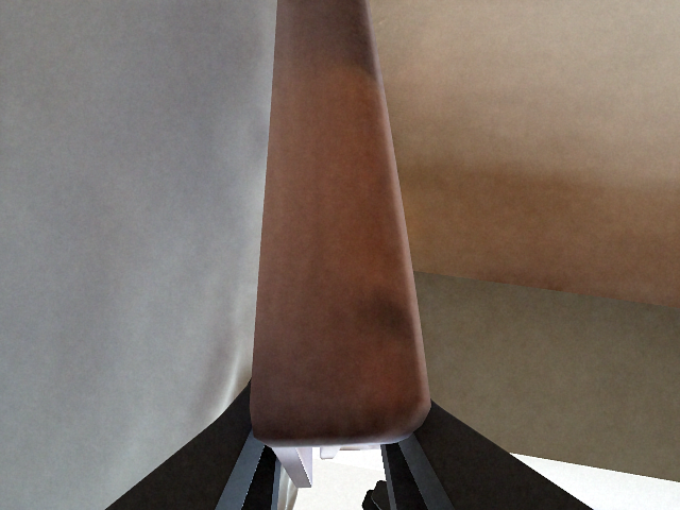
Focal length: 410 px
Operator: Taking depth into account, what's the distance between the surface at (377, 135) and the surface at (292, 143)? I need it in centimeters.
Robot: 2.1
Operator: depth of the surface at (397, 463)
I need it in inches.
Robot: 3.8
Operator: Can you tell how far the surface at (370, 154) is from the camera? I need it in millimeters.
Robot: 92
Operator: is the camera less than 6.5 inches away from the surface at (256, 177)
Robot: no
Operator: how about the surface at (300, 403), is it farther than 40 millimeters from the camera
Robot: yes
